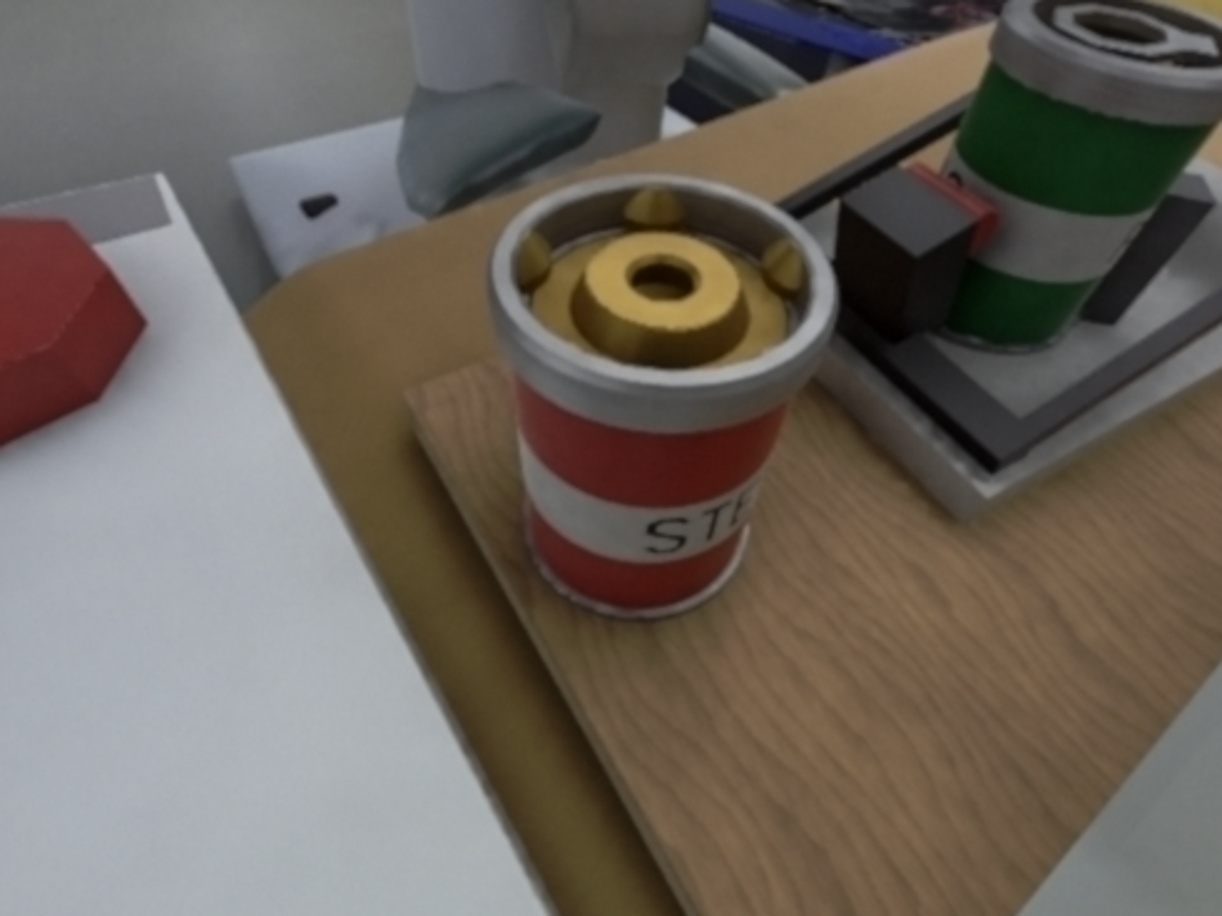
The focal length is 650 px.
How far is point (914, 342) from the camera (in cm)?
16.7
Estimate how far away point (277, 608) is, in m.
0.112
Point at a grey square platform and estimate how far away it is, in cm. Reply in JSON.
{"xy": [1220, 272], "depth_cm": 21.0}
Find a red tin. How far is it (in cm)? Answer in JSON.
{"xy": [660, 531], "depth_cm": 11.2}
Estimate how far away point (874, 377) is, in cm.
17.1
